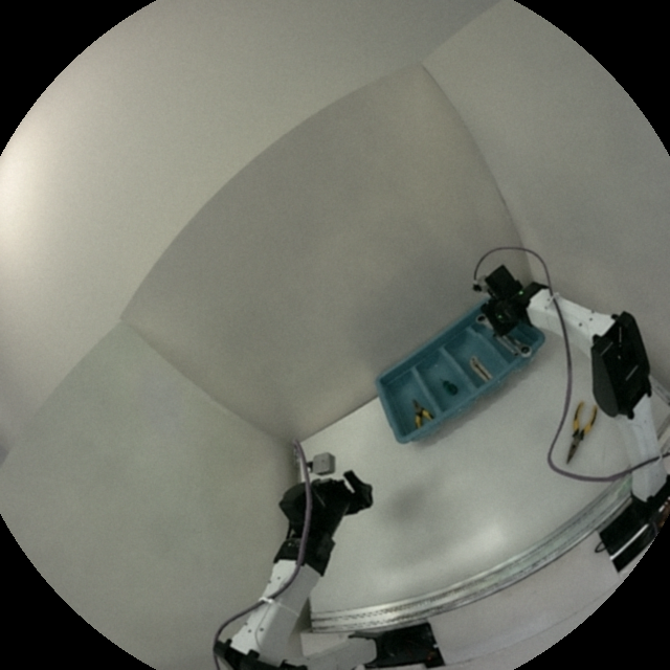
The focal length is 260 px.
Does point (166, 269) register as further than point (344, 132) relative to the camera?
Yes

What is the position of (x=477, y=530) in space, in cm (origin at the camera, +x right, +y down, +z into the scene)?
(33.6, 45.9, 42.9)

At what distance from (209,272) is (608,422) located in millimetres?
1136

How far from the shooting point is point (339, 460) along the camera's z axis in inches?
34.00

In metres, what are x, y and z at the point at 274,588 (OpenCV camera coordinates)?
(-0.088, 0.369, 0.245)

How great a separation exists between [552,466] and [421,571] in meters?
0.450

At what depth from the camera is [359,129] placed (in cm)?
53.5

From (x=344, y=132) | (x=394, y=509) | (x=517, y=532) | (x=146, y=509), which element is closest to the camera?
(x=517, y=532)

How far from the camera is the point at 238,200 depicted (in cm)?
59.2

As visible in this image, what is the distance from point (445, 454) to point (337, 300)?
0.548m

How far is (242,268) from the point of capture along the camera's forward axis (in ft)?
2.248

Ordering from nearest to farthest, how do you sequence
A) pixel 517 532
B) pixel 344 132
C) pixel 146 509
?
pixel 517 532 → pixel 146 509 → pixel 344 132

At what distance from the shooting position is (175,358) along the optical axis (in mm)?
792

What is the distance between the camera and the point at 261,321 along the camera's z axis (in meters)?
0.772

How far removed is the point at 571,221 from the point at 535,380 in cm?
44.5

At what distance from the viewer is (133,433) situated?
1.686 feet

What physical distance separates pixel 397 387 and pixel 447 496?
436 millimetres

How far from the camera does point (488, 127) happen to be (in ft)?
1.506

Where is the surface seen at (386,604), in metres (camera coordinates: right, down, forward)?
(0.133, 0.690, 0.404)

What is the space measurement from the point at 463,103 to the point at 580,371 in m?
0.809

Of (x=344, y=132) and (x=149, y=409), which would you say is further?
(x=149, y=409)

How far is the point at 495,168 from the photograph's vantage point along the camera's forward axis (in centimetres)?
57.2

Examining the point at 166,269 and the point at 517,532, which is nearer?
the point at 517,532
